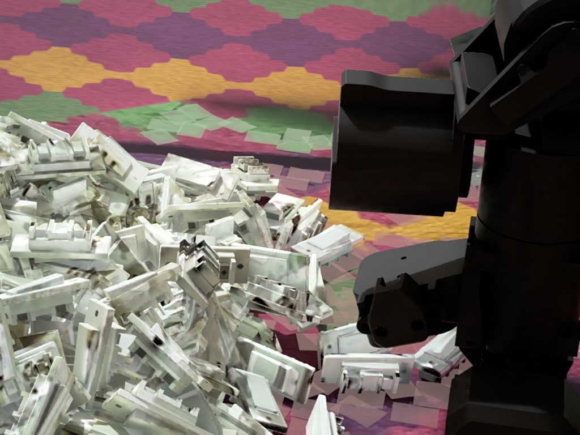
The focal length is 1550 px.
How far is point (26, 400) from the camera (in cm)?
77.8
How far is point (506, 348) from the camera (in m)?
0.760
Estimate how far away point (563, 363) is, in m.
0.768
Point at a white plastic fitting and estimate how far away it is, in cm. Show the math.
Location: (41, 237)
Endpoints: (13, 241), (111, 241)
Apparent span = 111 - 13 = 98 px
Physical span ~ 5.6 cm
Depth = focal length * physical span / apparent span = 1550 * 5.6 / 98 = 88.6 cm
